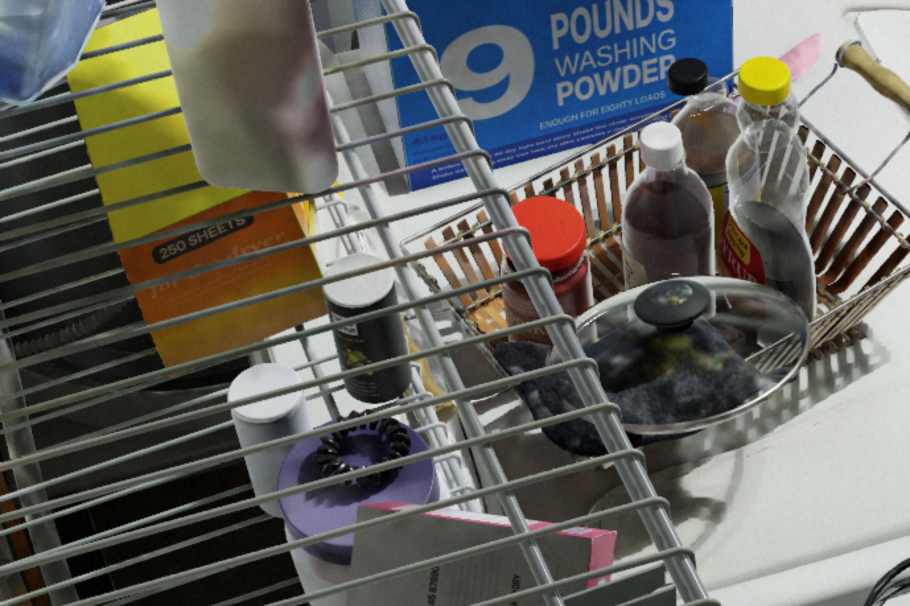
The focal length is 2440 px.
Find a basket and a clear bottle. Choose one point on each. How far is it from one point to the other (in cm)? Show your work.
Basket: at (859, 62), depth ≈ 186.3 cm
Clear bottle: at (662, 243), depth ≈ 178.4 cm
Gap in the image plane ≈ 21.0 cm
Depth gap = 186.3 - 178.4 = 7.9 cm
Total distance = sqrt(gap in the image plane^2 + depth gap^2) = sqrt(21.0^2 + 7.9^2) = 22.4 cm
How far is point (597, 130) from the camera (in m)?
2.015
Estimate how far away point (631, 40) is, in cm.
195.3
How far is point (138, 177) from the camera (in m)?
1.415
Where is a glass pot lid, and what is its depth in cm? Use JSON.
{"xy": [659, 380], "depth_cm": 168.0}
